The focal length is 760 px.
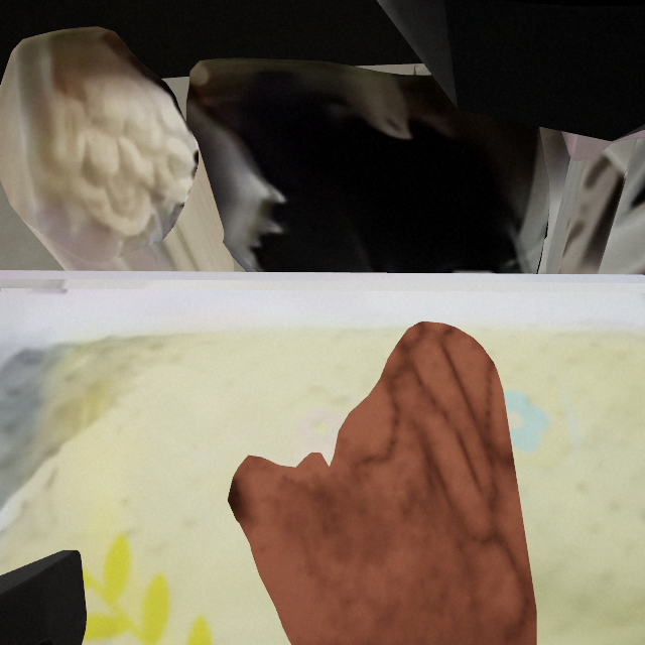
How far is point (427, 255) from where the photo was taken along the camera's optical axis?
2.146 ft

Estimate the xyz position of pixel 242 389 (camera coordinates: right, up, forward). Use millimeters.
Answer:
(-23, -19, 215)

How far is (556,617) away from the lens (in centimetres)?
17.5

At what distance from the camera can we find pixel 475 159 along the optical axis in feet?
2.212

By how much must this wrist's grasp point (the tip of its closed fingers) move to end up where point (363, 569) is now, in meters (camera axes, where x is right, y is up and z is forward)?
(0.000, -0.006, 0.027)

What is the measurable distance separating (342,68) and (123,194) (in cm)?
23.2

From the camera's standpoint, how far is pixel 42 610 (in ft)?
0.345

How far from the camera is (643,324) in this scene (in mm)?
236

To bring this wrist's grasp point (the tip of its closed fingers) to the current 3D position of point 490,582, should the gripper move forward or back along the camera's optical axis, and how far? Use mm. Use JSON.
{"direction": "forward", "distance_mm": 32}

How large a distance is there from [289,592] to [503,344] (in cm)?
10.8

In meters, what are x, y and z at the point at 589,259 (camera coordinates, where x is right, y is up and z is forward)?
(0.208, 0.049, 0.594)

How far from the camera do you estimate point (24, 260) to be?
0.712m

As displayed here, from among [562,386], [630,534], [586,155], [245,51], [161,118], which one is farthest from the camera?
[245,51]

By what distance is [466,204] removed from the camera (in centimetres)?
67.2

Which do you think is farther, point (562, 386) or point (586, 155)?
point (586, 155)

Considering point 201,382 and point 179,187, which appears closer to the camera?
point 201,382

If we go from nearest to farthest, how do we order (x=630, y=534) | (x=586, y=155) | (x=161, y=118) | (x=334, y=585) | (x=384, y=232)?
(x=334, y=585) < (x=630, y=534) < (x=586, y=155) < (x=161, y=118) < (x=384, y=232)

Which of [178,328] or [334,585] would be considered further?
[178,328]

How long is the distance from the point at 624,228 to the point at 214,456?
0.587m

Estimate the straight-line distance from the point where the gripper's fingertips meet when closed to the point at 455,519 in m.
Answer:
0.045

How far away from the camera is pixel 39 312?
241mm

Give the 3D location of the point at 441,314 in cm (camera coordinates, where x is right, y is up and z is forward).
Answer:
(3.8, 0.2, 24.0)

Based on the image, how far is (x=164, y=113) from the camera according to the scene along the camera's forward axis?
0.510 metres

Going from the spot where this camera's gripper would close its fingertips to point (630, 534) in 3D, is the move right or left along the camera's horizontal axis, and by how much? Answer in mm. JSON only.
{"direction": "right", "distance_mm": 68}

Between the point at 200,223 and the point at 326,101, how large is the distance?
0.176 m

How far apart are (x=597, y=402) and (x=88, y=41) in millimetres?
451

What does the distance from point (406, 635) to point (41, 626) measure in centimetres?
7.1
